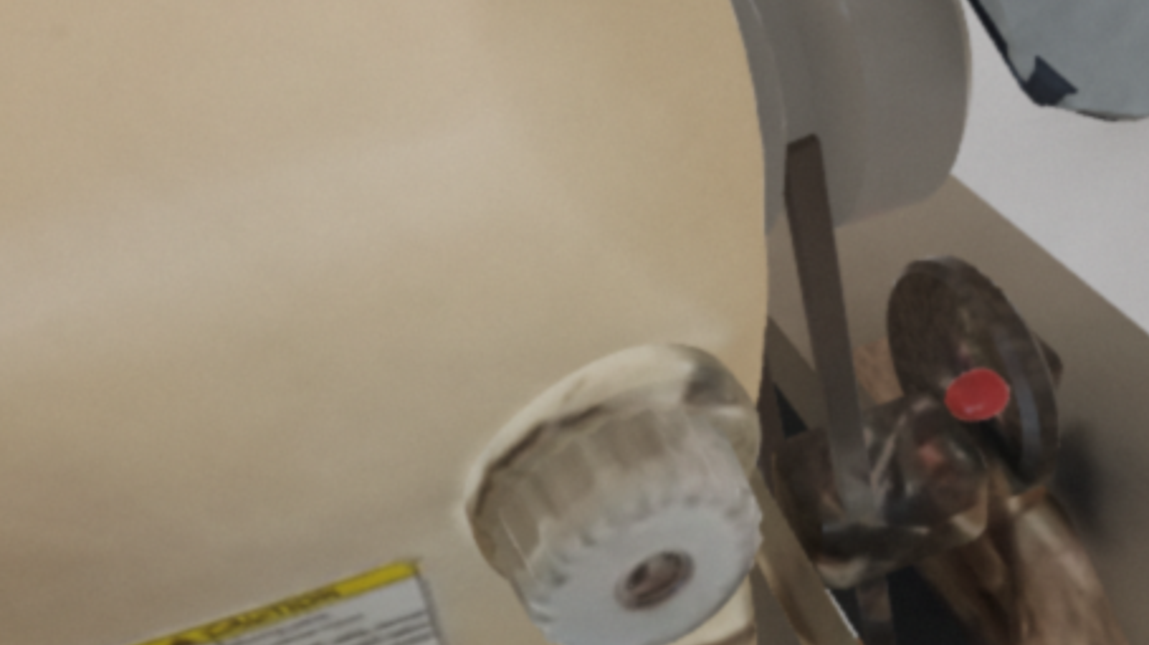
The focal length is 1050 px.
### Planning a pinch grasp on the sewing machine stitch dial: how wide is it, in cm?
4.1cm

